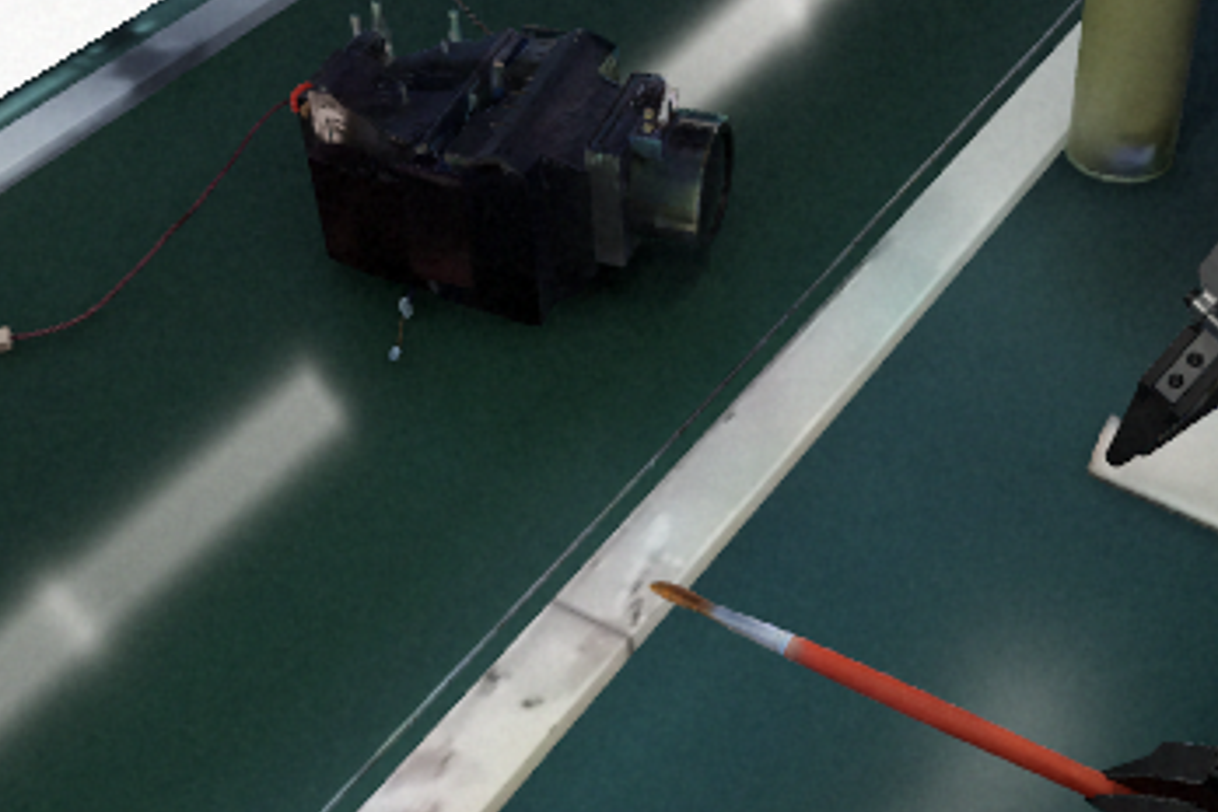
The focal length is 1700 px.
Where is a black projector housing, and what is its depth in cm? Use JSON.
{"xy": [551, 180], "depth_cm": 85.8}
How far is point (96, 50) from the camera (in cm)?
112.5
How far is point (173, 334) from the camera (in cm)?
91.1
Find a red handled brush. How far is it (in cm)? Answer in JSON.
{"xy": [1027, 750], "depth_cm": 56.1}
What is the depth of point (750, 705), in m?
0.718
